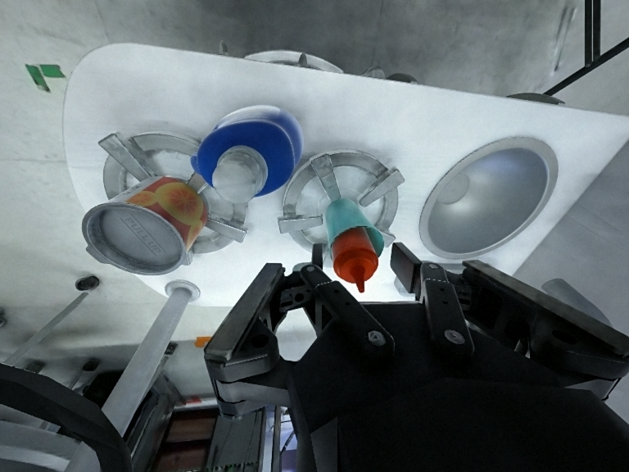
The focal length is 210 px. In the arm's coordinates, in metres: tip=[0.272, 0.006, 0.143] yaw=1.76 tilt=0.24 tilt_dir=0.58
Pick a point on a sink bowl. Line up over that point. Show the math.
Sink bowl: pixel (500, 179)
Spot straight below the gripper: (338, 210)
Offset right in the picture ~ 0.240 m
Offset up in the picture ~ 0.002 m
Picture right, in the arm's axes = (cos(yaw), sin(yaw)) = (cos(1.76), sin(1.76)) = (-0.188, 0.982)
Picture up, in the arm's axes = (-sin(yaw), cos(yaw)) = (-0.982, -0.188)
Move = offset right * picture right + offset up * picture up = 0.240 * (-0.188, 0.982) + 0.002 * (-0.982, -0.188) = (-0.047, 0.235) m
Goal = tip + move = (0.272, 0.006) + (-0.047, 0.235) = (0.225, 0.241) m
Distance to move = sqrt((-0.047)**2 + 0.235**2) = 0.240 m
Lined up to begin with (within 0.02 m)? 0.240 >= 0.02, so no
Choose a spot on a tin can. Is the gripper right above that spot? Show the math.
Tin can: pixel (178, 205)
Spot straight below the gripper: (338, 210)
Offset right in the picture ~ -0.137 m
Offset up in the picture ~ 0.035 m
Picture right, in the arm's axes = (cos(yaw), sin(yaw)) = (cos(1.76), sin(1.76)) = (-0.188, 0.982)
Picture up, in the arm's axes = (-sin(yaw), cos(yaw)) = (-0.982, -0.188)
Move = offset right * picture right + offset up * picture up = -0.137 * (-0.188, 0.982) + 0.035 * (-0.982, -0.188) = (-0.009, -0.141) m
Goal = tip + move = (0.272, 0.006) + (-0.009, -0.141) = (0.263, -0.135) m
Distance to move = sqrt((-0.009)**2 + (-0.141)**2) = 0.141 m
Lined up (within 0.02 m)? 0.141 >= 0.02, so no
